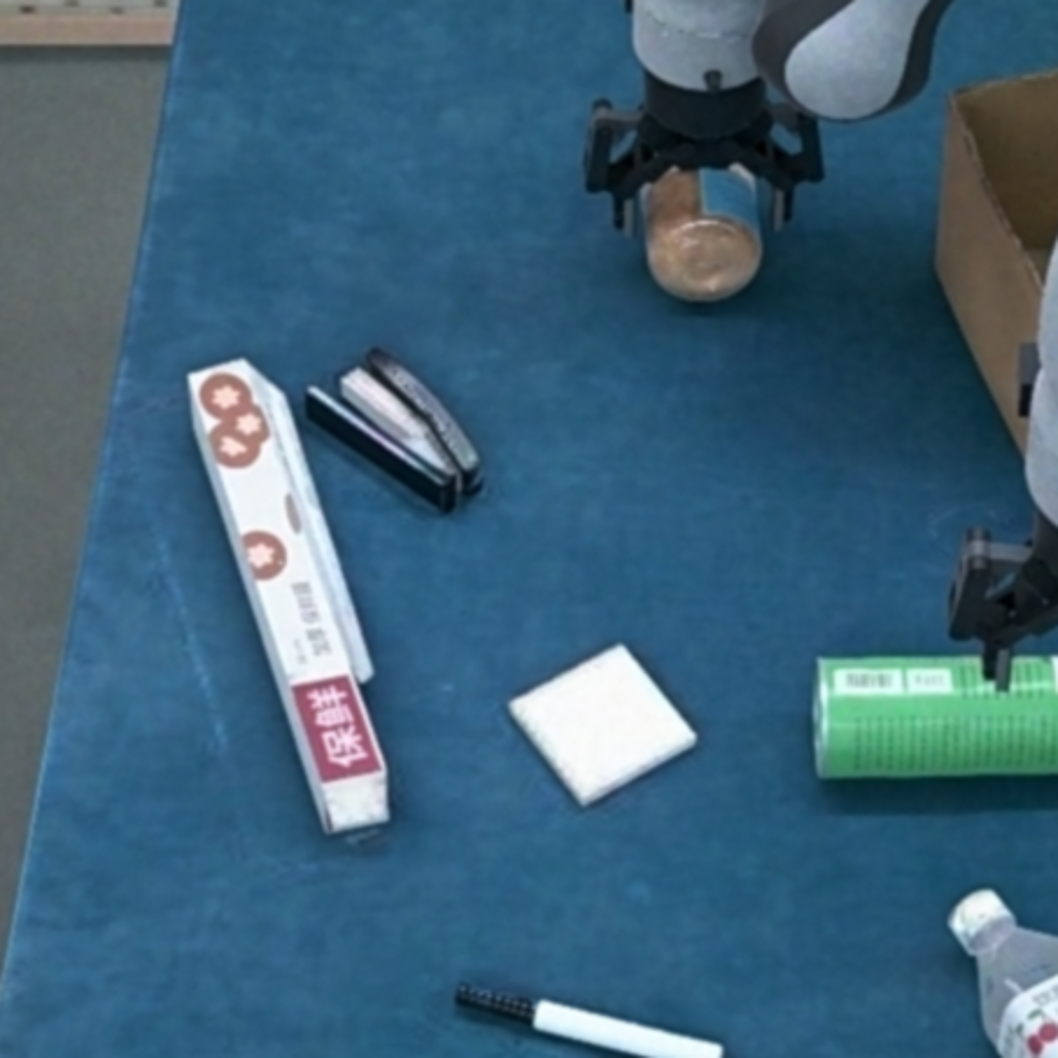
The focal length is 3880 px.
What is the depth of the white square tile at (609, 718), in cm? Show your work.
Actual size ≈ 7.9 cm
Edge pixels: (545, 754), (659, 691)
Size in the image = √((659 - 545)² + (754 - 691)²) = 130 px
Distance = focal length · actual size / size in the image = 3880 · 7.9 / 130 = 235.8 cm
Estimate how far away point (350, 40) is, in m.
2.613
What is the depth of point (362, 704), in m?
2.196
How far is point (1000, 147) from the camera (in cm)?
239.4
